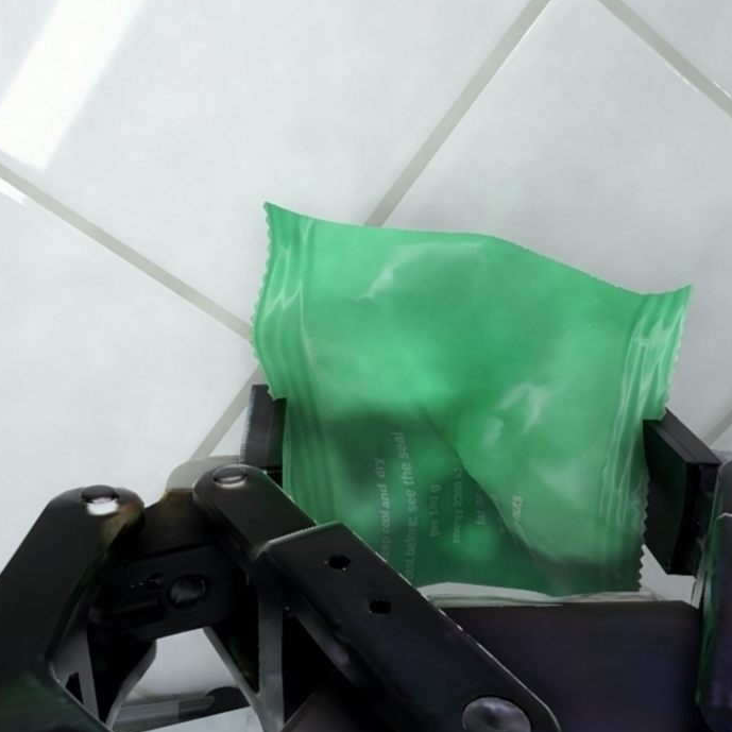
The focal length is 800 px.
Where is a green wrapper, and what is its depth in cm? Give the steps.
Location: (435, 384)
Edge pixels: (267, 383), (642, 440)
Apparent size = √((642 - 267)² + (440 - 383)²) = 379 px
True size ≈ 6.9 cm
Depth = focal length × true size / apparent size = 800 × 6.9 / 379 = 14.6 cm
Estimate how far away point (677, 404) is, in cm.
21.6
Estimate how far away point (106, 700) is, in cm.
10.9
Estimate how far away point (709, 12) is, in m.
0.179
